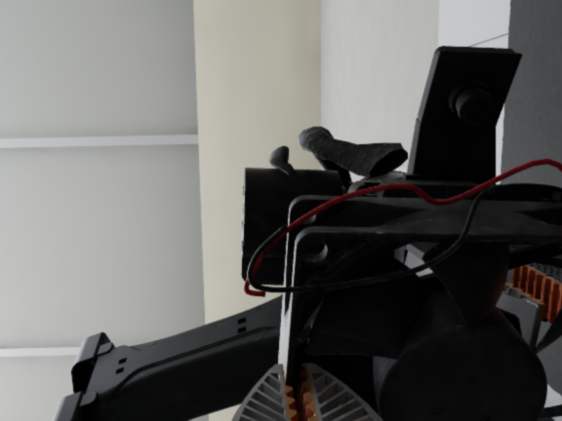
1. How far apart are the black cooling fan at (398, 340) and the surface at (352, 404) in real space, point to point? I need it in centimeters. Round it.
Roughly 2 centimeters
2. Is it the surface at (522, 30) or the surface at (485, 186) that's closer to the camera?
The surface at (485, 186)
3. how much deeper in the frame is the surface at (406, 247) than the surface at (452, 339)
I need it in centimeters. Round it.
Roughly 10 centimeters
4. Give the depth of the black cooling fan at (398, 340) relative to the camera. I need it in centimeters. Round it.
Roughly 14 centimeters
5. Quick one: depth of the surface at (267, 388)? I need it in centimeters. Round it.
Roughly 13 centimeters
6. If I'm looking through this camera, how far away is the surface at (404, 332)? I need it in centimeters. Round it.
Roughly 14 centimeters
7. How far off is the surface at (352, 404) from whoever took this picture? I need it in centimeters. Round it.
Roughly 13 centimeters
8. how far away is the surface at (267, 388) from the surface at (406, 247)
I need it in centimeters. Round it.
Roughly 12 centimeters
